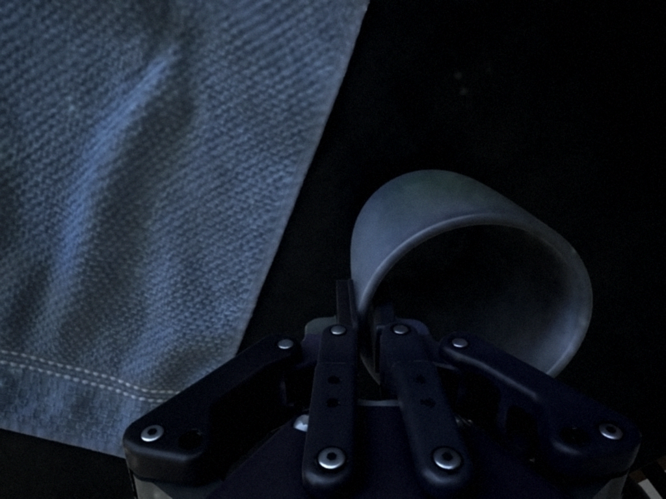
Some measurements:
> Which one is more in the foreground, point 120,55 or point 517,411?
point 517,411
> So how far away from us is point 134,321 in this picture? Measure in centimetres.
about 30 cm
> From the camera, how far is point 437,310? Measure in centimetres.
about 26 cm
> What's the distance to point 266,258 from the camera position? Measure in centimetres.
about 29 cm
